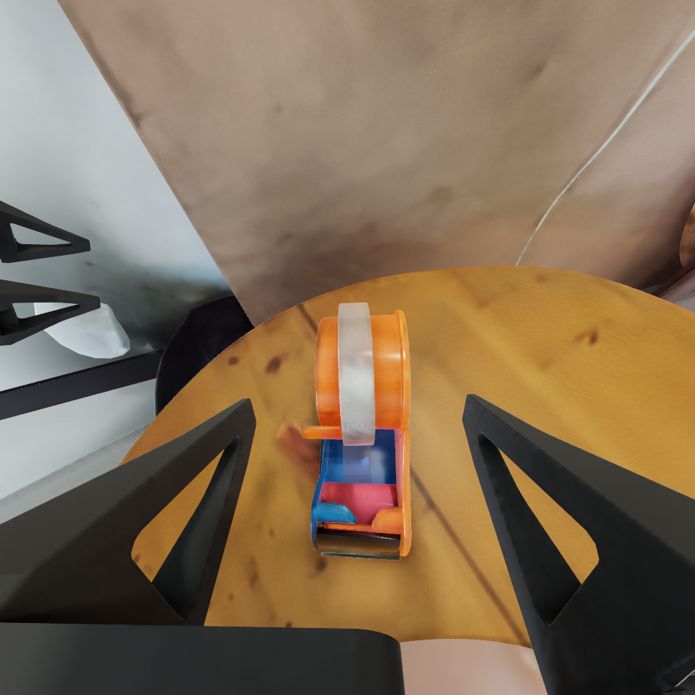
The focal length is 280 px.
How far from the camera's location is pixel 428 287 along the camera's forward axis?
11.29 inches

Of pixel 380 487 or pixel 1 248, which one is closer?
pixel 380 487

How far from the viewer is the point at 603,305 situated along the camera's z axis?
268 millimetres

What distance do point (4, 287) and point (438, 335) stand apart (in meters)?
0.37

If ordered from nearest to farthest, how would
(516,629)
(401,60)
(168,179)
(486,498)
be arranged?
(486,498)
(516,629)
(401,60)
(168,179)

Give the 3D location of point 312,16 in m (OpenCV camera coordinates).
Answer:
(-0.032, -0.301, 0.249)

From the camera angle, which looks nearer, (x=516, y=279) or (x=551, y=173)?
(x=516, y=279)

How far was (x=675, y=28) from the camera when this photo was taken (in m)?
0.33

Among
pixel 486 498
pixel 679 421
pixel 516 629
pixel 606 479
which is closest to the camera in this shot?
pixel 606 479

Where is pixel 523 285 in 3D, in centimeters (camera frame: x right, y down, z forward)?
(17.6, -6.3, 28.2)

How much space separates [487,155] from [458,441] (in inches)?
16.15

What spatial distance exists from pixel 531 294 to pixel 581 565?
0.701ft

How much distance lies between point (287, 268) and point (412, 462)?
0.37 m

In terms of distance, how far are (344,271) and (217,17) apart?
33.3cm

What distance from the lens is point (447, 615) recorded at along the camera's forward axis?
181 mm

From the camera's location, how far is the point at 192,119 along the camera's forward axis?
28.7cm

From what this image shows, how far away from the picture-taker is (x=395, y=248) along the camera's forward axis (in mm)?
502

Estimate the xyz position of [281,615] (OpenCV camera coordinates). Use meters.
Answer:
(-0.042, 0.169, 0.185)

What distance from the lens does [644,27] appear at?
0.32 metres

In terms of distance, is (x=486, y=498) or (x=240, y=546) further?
(x=240, y=546)

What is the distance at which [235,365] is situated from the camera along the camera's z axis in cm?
26.0

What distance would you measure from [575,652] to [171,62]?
42.9 cm

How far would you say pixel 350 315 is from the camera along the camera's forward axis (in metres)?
0.16
